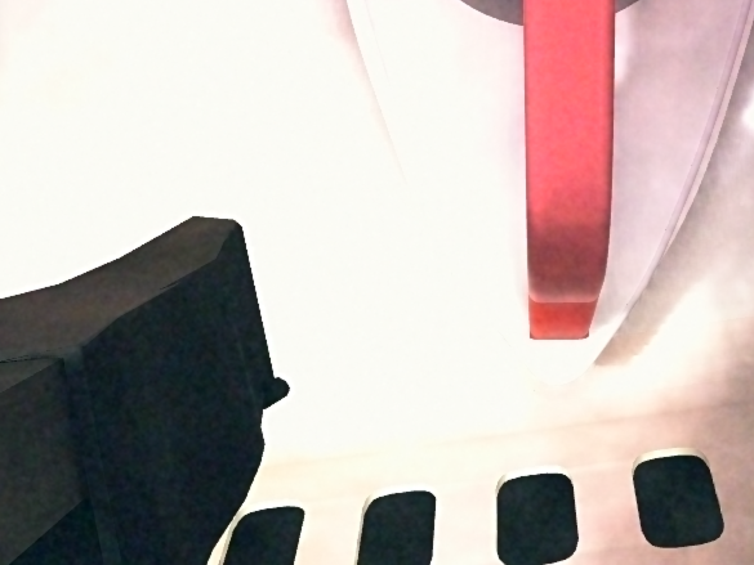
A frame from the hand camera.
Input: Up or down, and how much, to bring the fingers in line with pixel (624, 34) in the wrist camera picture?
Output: 0.011 meters up.
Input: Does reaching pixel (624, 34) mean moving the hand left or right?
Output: Right.
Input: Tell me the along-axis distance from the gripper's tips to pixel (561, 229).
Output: 0.036 meters.
